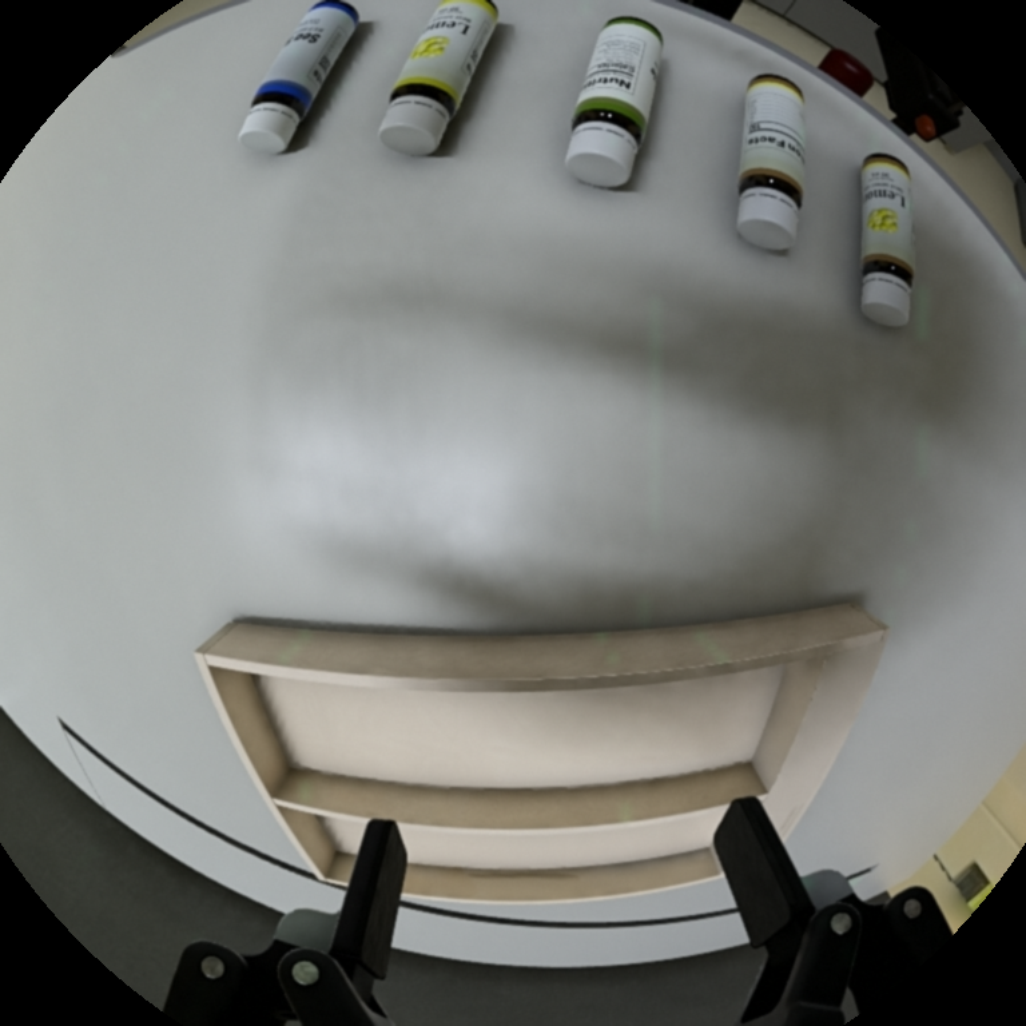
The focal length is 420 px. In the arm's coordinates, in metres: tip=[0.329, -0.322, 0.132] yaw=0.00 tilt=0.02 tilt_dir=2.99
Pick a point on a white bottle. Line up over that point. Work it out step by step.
White bottle: at (433, 56)
Spot straight below the gripper: (552, 678)
Gap right in the image ≈ -0.040 m
Gap up in the image ≈ 0.218 m
Image right, in the arm's axes = (cos(yaw), sin(yaw)) = (cos(0.00), sin(0.00)) = (1.000, 0.000)
Image up, in the arm's axes = (-sin(yaw), cos(yaw)) = (0.000, 1.000)
Move = gap right × image right + gap up × image up = -0.040 × (1.000, 0.000) + 0.218 × (0.000, 1.000) = (-0.040, 0.218) m
Target = tip + move = (0.329, -0.322) + (-0.040, 0.218) = (0.289, -0.104) m
Distance to move = √((-0.040)² + 0.218²) = 0.222 m
Lined up to begin with (within 0.02 m)? 0.222 ≥ 0.02, so no
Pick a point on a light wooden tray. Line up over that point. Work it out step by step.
Light wooden tray: at (512, 791)
Spot straight below the gripper: (552, 678)
Gap right in the image ≈ -0.014 m
Gap up in the image ≈ -0.069 m
Image right, in the arm's axes = (cos(yaw), sin(yaw)) = (cos(0.00), sin(0.00)) = (1.000, 0.000)
Image up, in the arm's axes = (-sin(yaw), cos(yaw)) = (0.000, 1.000)
Move = gap right × image right + gap up × image up = -0.014 × (1.000, 0.000) + (-0.069) × (0.000, 1.000) = (-0.014, -0.069) m
Target = tip + move = (0.329, -0.322) + (-0.014, -0.069) = (0.315, -0.391) m
Distance to move = √((-0.014)² + (-0.069)²) = 0.070 m
Lined up to begin with (within 0.02 m)? 0.070 ≥ 0.02, so no
